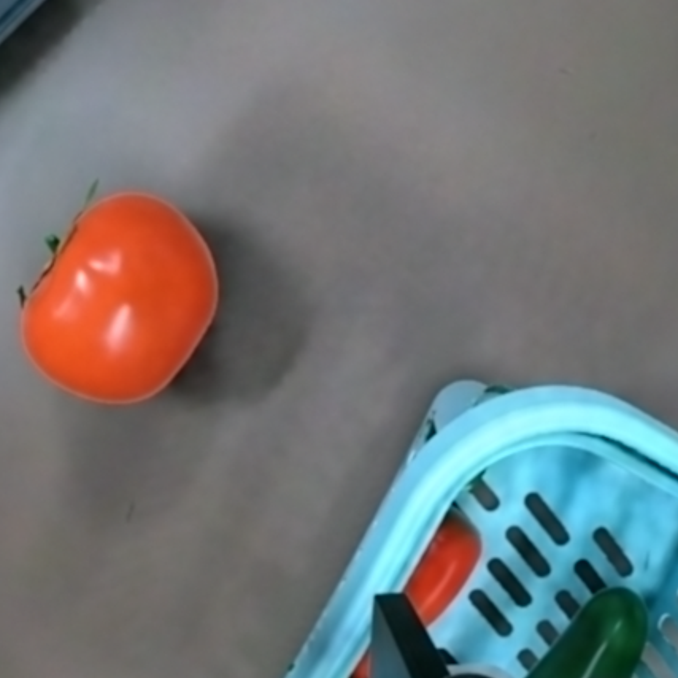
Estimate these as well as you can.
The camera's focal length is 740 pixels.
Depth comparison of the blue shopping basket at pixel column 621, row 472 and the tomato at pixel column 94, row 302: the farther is the blue shopping basket.
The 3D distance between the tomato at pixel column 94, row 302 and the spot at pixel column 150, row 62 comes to 14.1 centimetres.
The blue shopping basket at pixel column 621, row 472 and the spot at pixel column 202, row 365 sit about 20.4 centimetres from each other.
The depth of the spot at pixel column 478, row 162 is 32.4 centimetres.
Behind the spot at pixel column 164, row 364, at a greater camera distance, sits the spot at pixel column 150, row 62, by 5.9 centimetres.
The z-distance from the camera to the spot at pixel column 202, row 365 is 33.5 centimetres.
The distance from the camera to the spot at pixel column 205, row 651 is 35.1 centimetres.
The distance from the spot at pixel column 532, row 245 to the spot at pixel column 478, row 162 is 4.3 centimetres.
